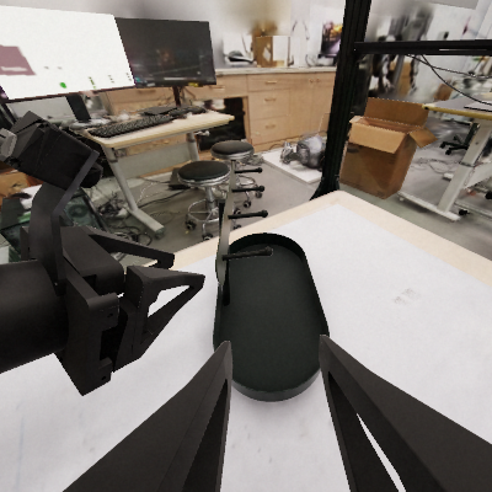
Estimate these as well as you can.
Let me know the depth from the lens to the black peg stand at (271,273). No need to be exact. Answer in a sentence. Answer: The camera is 43 centimeters from the black peg stand at (271,273).
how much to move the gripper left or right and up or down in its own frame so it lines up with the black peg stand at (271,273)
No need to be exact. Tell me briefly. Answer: Move 1 centimeter right and 11 centimeters down.
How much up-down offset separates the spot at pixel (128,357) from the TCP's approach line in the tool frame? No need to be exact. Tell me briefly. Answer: 4 centimeters down in the tool frame.
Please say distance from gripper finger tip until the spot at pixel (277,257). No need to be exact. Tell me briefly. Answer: It measures 36 centimeters.
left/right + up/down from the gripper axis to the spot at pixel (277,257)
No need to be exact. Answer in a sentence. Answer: It's 3 centimeters right and 10 centimeters down in the gripper's frame.
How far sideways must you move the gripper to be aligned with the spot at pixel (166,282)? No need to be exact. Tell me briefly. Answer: Just about 7 centimeters left.
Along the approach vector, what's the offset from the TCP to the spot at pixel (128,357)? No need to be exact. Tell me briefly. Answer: 4 centimeters.
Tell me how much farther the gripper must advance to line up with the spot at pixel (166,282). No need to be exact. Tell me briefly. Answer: 6 centimeters.
